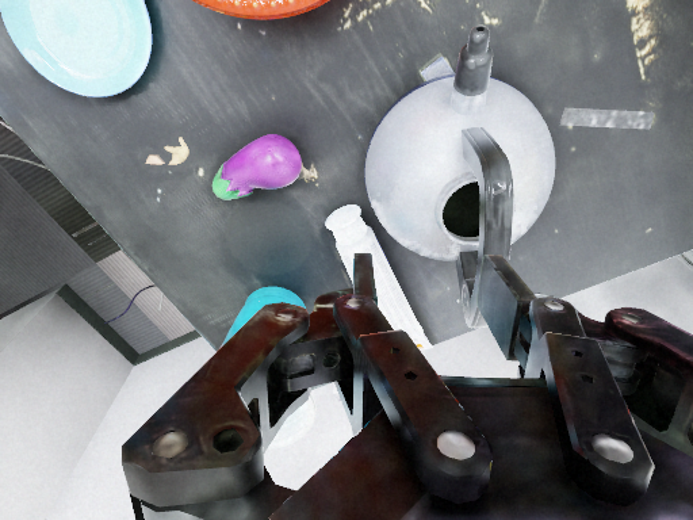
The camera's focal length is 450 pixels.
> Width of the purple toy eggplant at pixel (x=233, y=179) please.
3.3 cm.
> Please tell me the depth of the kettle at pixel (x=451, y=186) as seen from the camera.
27.8 cm.
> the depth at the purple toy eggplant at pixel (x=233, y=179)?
34.4 cm.
